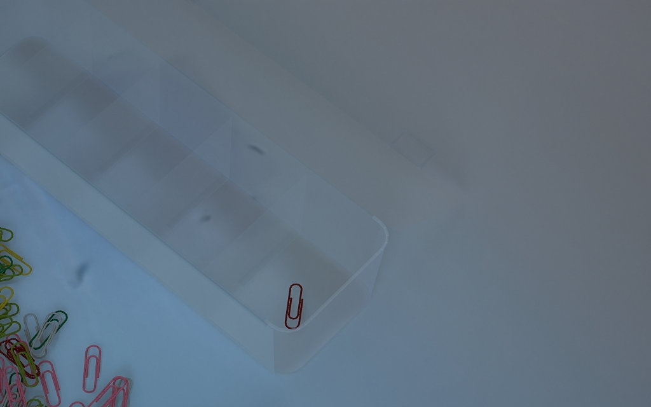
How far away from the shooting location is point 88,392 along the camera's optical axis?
1.016 metres

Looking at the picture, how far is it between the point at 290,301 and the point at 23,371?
0.146m

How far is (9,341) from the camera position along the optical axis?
3.368 ft

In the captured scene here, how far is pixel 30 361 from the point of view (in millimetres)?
1018

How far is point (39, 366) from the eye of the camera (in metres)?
1.023

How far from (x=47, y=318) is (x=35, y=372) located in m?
0.035

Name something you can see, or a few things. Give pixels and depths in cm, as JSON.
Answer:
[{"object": "clear plastic organizer", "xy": [182, 248], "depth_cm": 106.5}, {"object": "pink paper clip", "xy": [114, 395], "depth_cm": 101.0}, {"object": "red paper clip", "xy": [299, 317], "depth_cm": 103.9}, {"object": "white paper clip", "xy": [54, 332], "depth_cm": 103.1}]

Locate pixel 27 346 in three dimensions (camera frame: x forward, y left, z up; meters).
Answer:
(1.029, 0.158, -0.076)

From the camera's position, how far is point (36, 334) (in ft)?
3.382

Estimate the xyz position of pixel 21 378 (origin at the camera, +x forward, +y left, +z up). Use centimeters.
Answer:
(101.6, 15.9, -9.1)

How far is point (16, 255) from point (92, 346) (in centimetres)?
7.2

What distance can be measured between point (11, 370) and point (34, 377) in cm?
1.6

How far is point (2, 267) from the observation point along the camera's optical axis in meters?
1.048

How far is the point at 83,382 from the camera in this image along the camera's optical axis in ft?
3.341

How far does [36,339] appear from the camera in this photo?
3.370 ft
